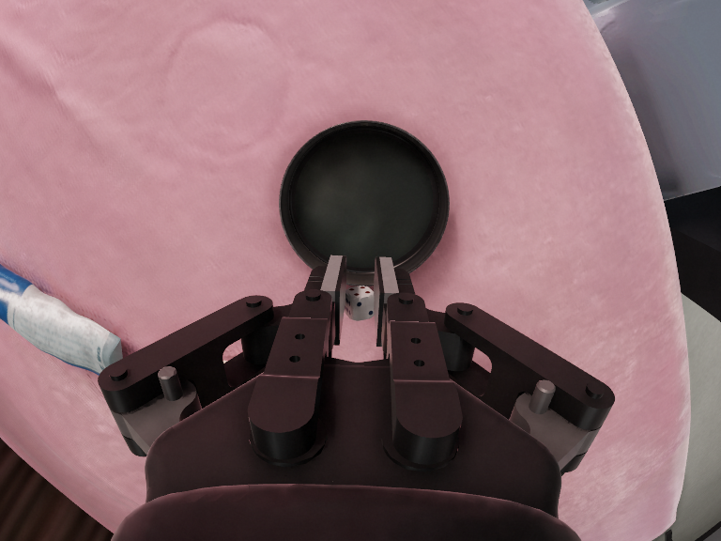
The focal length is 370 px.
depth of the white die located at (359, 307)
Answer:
6.1 inches
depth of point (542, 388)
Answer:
3.0 inches
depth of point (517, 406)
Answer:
3.2 inches
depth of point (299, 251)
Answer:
7.2 inches
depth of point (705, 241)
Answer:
13.3 inches
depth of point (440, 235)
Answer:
7.0 inches
